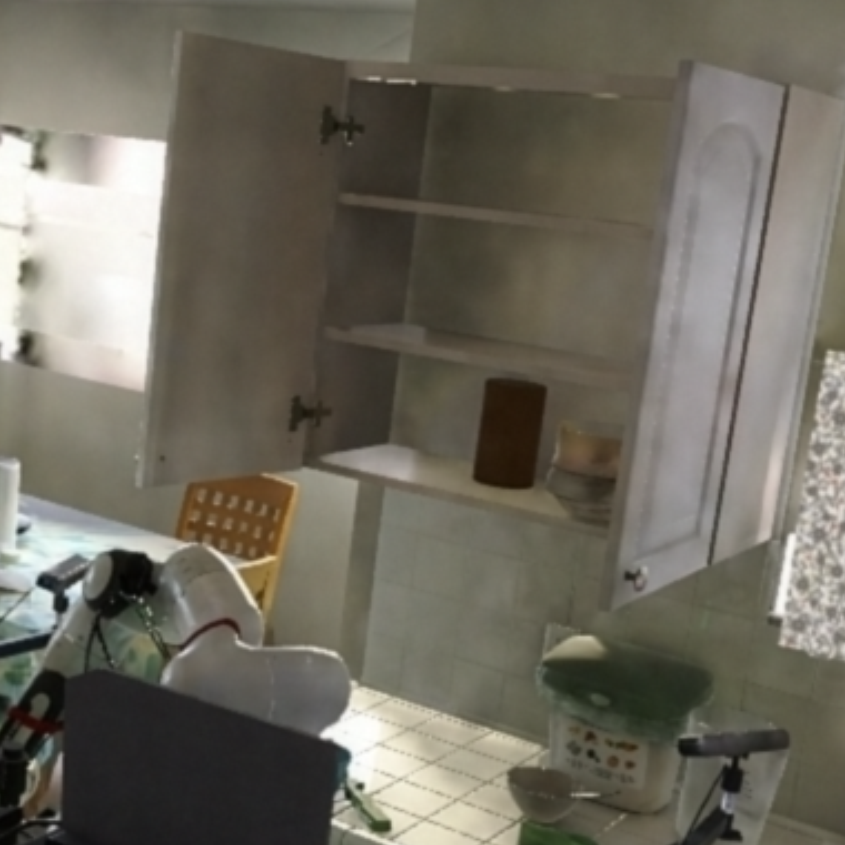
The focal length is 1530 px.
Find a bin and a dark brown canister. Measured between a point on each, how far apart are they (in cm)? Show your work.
Bin: pixel (628, 717), depth ≈ 253.8 cm
Dark brown canister: pixel (505, 423), depth ≈ 266.0 cm
Gap in the image plane ≈ 52.3 cm
Depth gap = 266.0 − 253.8 = 12.2 cm
Distance = √(gap in the image plane² + depth gap²) = √(52.3² + 12.2²) = 53.7 cm
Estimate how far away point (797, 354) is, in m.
2.501
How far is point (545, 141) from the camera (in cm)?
275.4
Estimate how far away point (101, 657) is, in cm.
228.4
